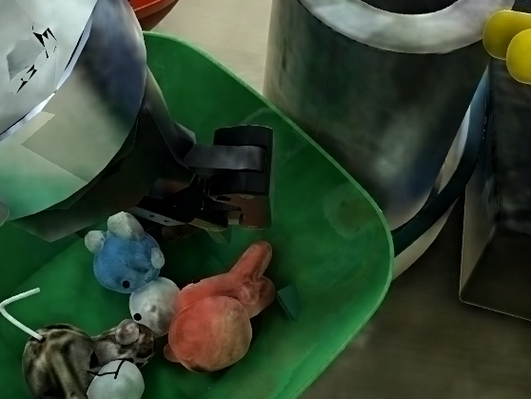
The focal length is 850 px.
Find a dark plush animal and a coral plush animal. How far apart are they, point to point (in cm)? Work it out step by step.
Dark plush animal: pixel (71, 392), depth: about 37.2 cm
Coral plush animal: pixel (224, 313), depth: about 39.3 cm
Offset in the image plane: about 7.1 cm
Depth offset = 39.3 - 37.2 = 2.1 cm
Distance = sqrt(offset in the image plane^2 + depth offset^2) = sqrt(7.1^2 + 2.1^2) = 7.4 cm
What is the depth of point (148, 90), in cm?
27.9
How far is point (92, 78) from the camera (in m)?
0.209
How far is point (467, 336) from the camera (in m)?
0.452
